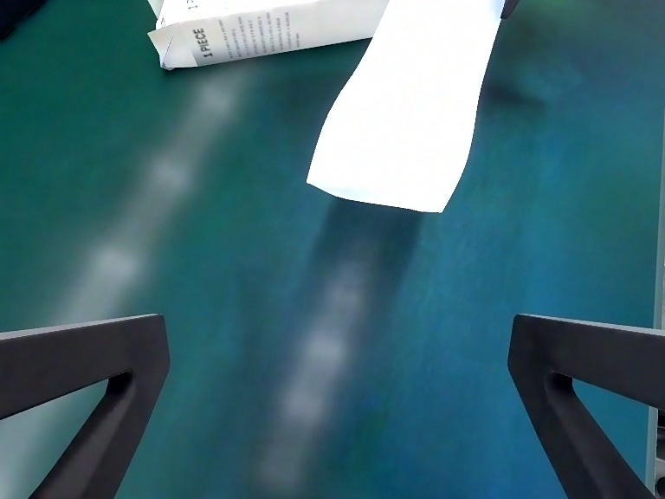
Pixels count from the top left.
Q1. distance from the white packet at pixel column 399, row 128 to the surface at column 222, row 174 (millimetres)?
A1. 151 millimeters

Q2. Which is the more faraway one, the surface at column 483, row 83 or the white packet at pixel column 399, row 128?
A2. the surface at column 483, row 83

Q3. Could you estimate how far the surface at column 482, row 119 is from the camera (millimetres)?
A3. 267 millimeters

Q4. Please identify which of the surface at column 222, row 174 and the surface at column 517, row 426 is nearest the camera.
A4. the surface at column 517, row 426

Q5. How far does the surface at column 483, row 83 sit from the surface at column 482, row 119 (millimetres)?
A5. 33 millimeters

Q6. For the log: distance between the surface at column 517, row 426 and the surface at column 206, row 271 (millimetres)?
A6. 199 millimeters

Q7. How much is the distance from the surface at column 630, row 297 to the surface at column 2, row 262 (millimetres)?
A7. 386 millimeters

